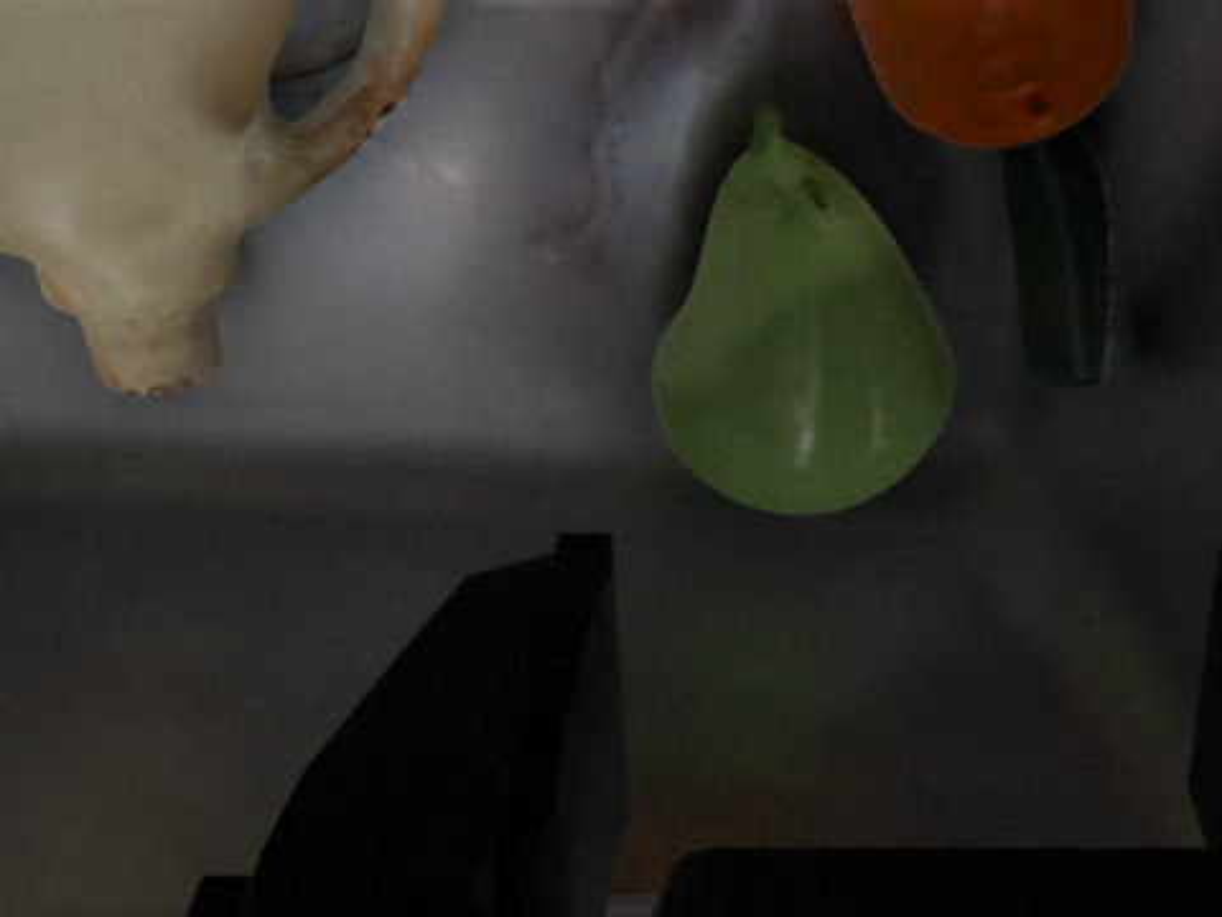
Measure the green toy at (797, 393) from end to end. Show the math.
Physical size ≈ 3.5 cm
Edges: (754, 506), (870, 208)
Apparent size = √((870 - 754)² + (506 - 208)²) = 320 px
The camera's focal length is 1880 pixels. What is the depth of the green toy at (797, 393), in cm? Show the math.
Depth = focal length · physical size / apparent size = 1880 · 3.5 / 320 = 20.6 cm
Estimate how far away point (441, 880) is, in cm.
11.0
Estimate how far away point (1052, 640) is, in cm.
23.0
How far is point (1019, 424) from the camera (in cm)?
24.6
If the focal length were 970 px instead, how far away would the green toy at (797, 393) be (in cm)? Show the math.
Depth = focal length · physical size / apparent size = 970 · 3.5 / 320 = 10.6 cm
